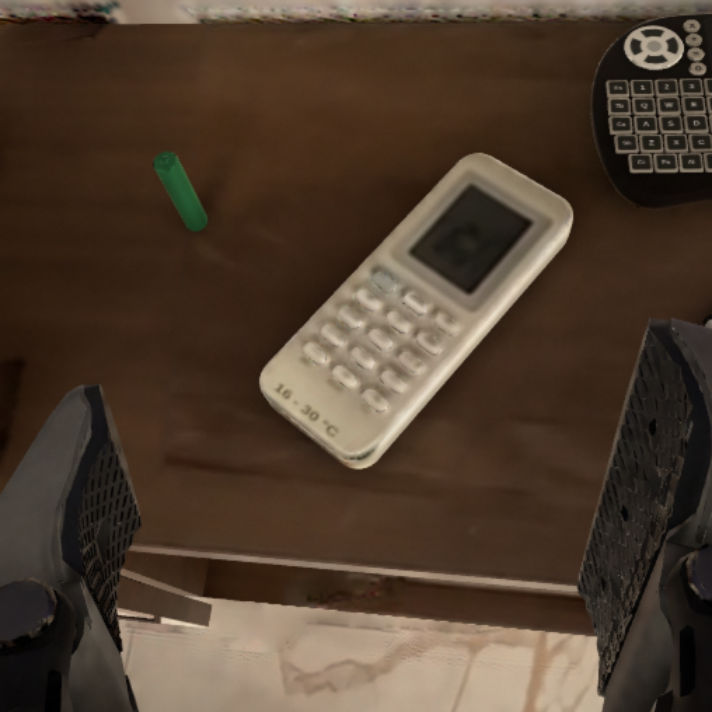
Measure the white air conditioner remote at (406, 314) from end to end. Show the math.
Actual span ≈ 13.6 cm
Opposite edges: (304, 432), (526, 176)
Span in pixels = √((526 − 304)² + (432 − 176)²) = 339 px
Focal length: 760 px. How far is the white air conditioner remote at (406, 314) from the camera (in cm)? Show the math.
Depth = focal length × actual span ÷ span in pixels = 760 × 13.6 ÷ 339 = 30.5 cm
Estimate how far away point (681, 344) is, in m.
0.091
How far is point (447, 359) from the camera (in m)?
0.281
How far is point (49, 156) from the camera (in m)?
0.367
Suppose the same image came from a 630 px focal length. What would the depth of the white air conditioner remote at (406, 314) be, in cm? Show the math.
Depth = focal length × actual span ÷ span in pixels = 630 × 13.6 ÷ 339 = 25.3 cm
